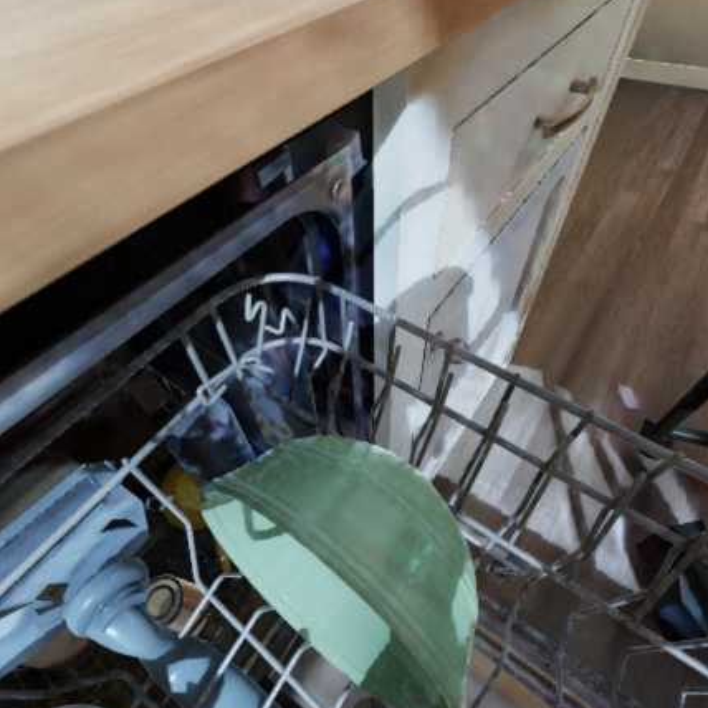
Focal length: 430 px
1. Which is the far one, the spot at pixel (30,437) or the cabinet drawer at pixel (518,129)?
spot at pixel (30,437)
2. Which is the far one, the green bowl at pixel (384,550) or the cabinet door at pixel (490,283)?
cabinet door
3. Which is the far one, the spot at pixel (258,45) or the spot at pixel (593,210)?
spot at pixel (593,210)
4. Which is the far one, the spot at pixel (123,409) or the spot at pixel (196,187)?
spot at pixel (123,409)
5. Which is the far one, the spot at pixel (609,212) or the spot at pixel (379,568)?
spot at pixel (609,212)
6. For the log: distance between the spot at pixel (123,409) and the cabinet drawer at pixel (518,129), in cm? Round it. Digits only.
58
